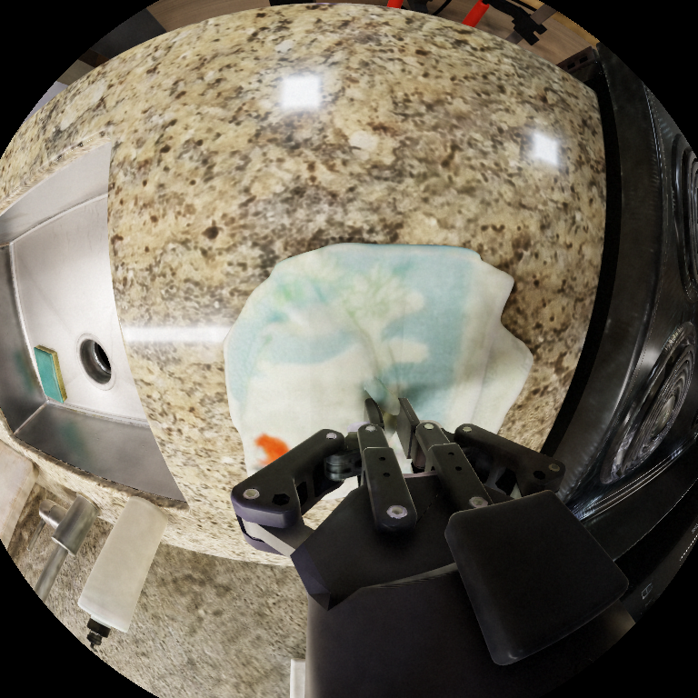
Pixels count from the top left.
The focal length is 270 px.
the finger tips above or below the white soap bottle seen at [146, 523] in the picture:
Above
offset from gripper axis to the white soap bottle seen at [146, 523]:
Left by 26 cm / down by 17 cm
